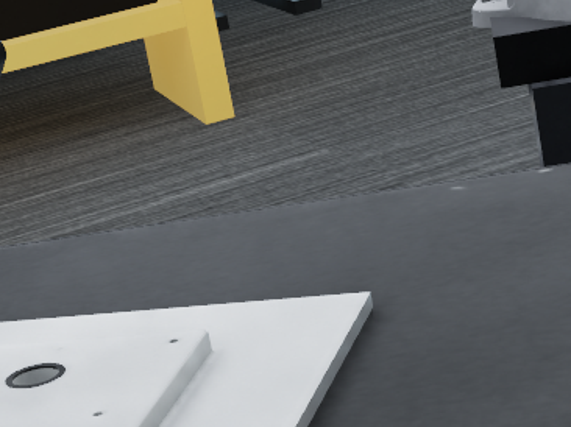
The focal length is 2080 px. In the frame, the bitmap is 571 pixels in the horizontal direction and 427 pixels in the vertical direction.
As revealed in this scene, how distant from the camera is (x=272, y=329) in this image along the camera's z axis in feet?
2.480

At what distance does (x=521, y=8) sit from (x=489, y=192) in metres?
0.213

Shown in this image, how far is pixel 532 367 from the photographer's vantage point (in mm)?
698

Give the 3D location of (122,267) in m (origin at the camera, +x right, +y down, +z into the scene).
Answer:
(-0.069, 0.023, 0.881)

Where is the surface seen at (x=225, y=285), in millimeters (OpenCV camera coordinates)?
(-24, 29, 834)

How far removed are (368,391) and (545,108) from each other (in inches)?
14.72

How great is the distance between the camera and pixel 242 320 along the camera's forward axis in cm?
77.1

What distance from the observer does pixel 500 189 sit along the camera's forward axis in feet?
2.916

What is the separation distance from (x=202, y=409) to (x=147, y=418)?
26 mm

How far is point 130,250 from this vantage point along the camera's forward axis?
35.52 inches

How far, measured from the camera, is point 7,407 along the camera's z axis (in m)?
0.704

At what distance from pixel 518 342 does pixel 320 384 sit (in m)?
0.073

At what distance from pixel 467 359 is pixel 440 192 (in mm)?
194

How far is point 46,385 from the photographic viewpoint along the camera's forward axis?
2.354 feet

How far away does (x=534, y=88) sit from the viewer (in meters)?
1.042

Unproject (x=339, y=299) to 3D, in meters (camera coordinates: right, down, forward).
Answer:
(0.020, 0.032, 0.773)

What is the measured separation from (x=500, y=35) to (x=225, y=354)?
361 mm

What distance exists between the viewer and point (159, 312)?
2.611 ft
